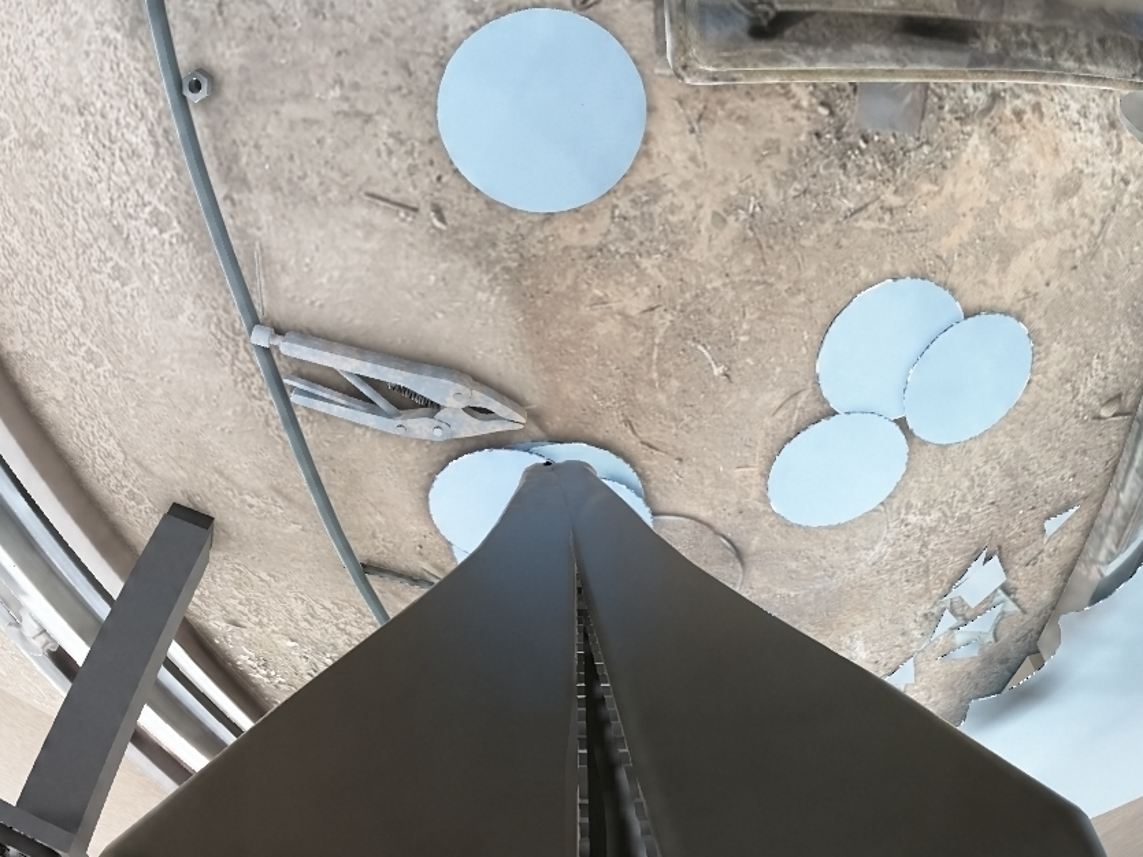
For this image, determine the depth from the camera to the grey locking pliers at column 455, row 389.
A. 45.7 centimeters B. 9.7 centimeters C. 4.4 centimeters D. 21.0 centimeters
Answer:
A.
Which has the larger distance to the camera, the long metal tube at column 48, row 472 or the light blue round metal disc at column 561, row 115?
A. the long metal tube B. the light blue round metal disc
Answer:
A.
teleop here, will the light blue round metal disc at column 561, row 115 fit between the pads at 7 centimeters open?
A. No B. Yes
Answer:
A.
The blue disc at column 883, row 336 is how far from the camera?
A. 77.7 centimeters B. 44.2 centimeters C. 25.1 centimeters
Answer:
B.
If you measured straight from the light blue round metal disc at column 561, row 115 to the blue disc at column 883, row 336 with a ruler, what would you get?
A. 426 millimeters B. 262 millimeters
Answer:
B.
